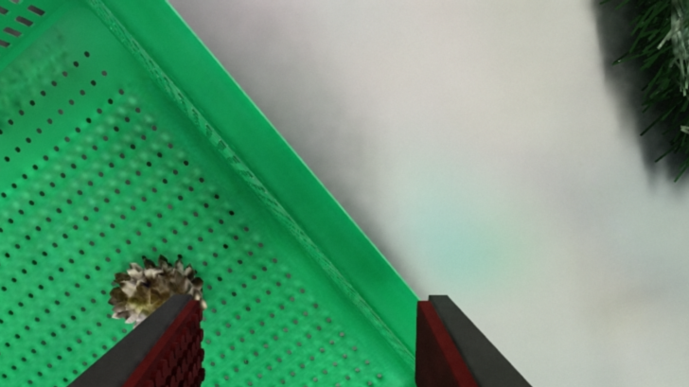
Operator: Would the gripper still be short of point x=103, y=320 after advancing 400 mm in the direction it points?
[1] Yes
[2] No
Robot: 2
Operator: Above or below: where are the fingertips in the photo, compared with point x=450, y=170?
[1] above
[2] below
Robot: 2
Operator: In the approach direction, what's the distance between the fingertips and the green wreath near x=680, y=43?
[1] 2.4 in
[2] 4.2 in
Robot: 2
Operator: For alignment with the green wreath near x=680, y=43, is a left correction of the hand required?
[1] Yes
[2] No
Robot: 2
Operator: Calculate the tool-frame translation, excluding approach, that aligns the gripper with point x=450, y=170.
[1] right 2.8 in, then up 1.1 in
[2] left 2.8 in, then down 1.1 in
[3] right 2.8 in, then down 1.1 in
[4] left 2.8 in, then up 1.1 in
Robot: 1
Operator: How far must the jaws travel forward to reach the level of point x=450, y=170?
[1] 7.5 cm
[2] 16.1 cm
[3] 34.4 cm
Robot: 2
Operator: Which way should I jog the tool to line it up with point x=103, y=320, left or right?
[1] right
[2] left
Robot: 2
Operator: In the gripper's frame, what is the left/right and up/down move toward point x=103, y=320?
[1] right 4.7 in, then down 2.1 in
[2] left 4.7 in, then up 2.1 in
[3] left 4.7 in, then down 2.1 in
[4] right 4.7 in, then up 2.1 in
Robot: 3
